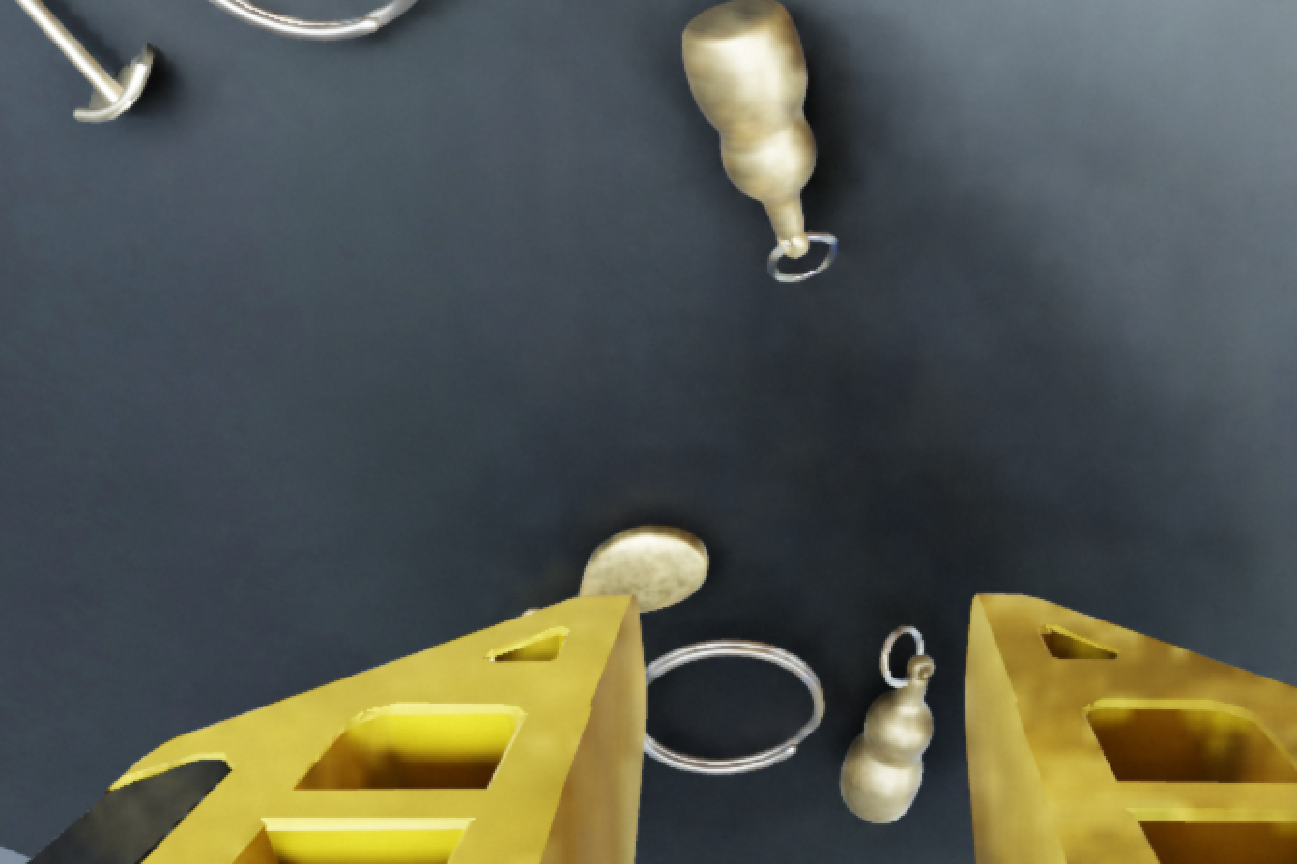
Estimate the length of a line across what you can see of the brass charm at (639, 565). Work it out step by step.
Real size ≈ 1.5 cm
Edges: (591, 556), (705, 578)
Apparent size = √((705 − 591)² + (578 − 556)²) = 116 px
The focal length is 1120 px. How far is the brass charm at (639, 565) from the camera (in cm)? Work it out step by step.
Distance from the camera = focal length × real size / apparent size = 1120 × 1.5 / 116 = 14.5 cm
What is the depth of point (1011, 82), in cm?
11.6
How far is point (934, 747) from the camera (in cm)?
17.0
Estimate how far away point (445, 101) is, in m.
0.114
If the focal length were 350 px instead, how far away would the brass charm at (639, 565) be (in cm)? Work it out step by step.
Distance from the camera = focal length × real size / apparent size = 350 × 1.5 / 116 = 4.5 cm
